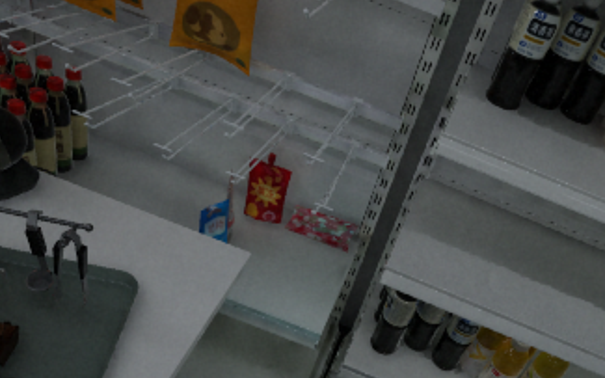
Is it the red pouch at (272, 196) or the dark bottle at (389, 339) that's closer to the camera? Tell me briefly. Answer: Going with the dark bottle.
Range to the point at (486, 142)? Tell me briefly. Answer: About 3.1 ft from the camera.
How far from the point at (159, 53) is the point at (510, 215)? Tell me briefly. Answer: Just about 2.9 ft.
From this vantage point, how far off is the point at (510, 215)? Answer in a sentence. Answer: Its depth is about 4.3 ft.
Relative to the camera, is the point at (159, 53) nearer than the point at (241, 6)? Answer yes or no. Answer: no
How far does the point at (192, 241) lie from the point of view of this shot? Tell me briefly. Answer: Roughly 3.3 ft from the viewpoint.
